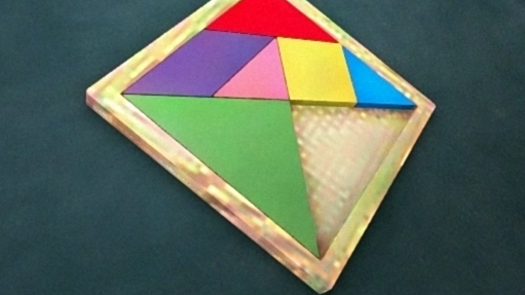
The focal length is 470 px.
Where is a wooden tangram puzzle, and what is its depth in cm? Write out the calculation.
Pixel: (360, 145)
Endpoints: (169, 30), (381, 202)
Size in pixels = sqrt((381 - 169)^2 + (202 - 30)^2) = 273 px
Actual size: about 11.8 cm
Depth = focal length * actual size / size in pixels = 470 * 11.8 / 273 = 20.3 cm
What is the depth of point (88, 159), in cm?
17.1
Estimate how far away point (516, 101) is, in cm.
29.2
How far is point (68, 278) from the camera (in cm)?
15.0
